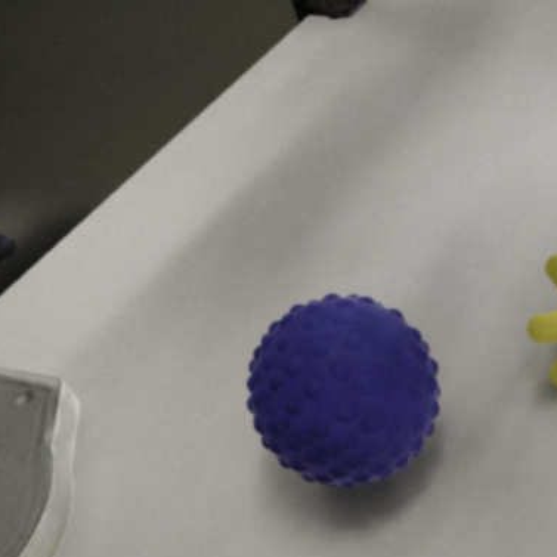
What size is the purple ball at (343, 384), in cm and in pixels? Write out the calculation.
Physical size ~ 8.0 cm
Edges: (343, 297), (343, 487)
Size in pixels = 487 - 297 = 190 px
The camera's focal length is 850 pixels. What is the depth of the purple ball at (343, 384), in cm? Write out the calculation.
Distance = focal length * physical size / size in pixels = 850 * 8.0 / 190 = 35.8 cm
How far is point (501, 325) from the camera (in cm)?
43.3
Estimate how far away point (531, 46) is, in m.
0.608
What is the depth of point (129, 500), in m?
0.427
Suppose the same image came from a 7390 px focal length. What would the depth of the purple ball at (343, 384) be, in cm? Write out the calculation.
Distance = focal length * physical size / size in pixels = 7390 * 8.0 / 190 = 311.2 cm
